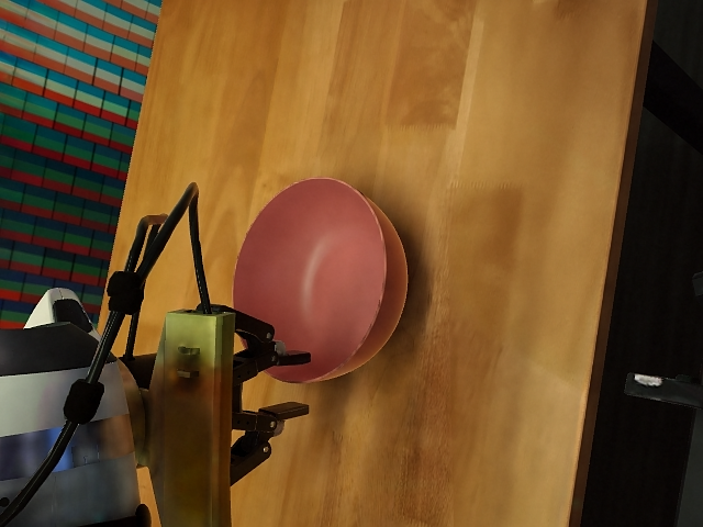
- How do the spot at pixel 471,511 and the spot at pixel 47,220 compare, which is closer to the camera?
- The spot at pixel 471,511.
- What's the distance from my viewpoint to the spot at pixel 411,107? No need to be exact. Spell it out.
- Seventy-four centimetres.
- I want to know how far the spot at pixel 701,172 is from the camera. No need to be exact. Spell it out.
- One hundred thirty-one centimetres.
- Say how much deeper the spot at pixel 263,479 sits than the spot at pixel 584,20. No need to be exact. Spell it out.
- Thirteen centimetres.
